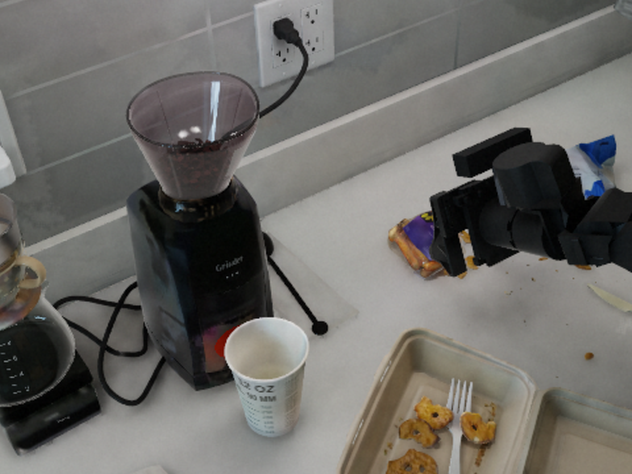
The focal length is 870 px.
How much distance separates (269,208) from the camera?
4.118 ft

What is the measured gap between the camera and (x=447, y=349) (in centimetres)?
99.5

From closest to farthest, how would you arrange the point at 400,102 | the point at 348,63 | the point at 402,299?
the point at 402,299, the point at 348,63, the point at 400,102

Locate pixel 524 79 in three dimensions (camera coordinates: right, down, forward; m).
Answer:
(0.339, -0.256, 1.433)

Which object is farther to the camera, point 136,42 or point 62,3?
point 136,42

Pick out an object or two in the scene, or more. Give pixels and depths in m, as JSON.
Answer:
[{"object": "black coffee grinder", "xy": [162, 227], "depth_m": 0.915}, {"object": "glass coffee carafe", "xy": [9, 369], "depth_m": 0.941}, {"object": "paper cup", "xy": [283, 350], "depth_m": 0.970}]

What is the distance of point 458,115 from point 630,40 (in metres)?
0.388

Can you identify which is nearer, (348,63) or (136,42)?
(136,42)

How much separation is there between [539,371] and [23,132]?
65.7 cm

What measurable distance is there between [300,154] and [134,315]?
0.325m

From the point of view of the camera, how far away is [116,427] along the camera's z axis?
986 millimetres

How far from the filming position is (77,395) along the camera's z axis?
1000 millimetres

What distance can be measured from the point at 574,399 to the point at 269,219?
49.8 cm

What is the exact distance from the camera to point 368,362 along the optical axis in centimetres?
104.8

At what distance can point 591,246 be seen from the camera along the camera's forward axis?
86.7cm

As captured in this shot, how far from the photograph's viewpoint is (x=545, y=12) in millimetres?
1396

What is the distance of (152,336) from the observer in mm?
1071

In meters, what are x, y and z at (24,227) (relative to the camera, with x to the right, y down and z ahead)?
(-0.356, -0.012, 1.050)
